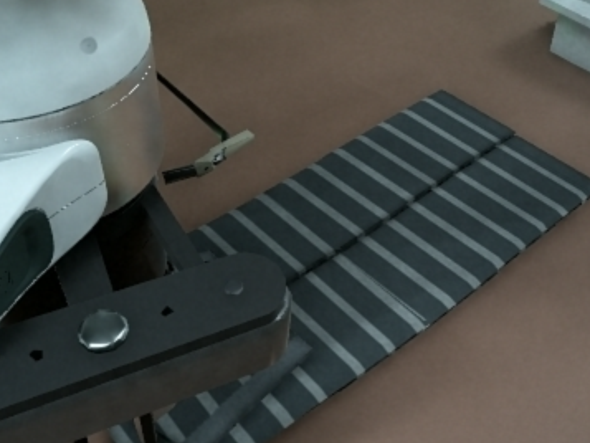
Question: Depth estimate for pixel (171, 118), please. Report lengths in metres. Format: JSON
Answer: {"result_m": 0.705}

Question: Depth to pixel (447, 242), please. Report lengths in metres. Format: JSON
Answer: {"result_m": 0.585}

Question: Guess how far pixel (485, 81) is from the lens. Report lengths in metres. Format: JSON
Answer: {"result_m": 0.745}

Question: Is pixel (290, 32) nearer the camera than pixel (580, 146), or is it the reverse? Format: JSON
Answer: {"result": "pixel (580, 146)"}

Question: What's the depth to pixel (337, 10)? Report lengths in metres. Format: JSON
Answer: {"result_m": 0.836}

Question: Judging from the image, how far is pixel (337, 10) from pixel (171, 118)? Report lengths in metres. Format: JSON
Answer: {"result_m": 0.234}

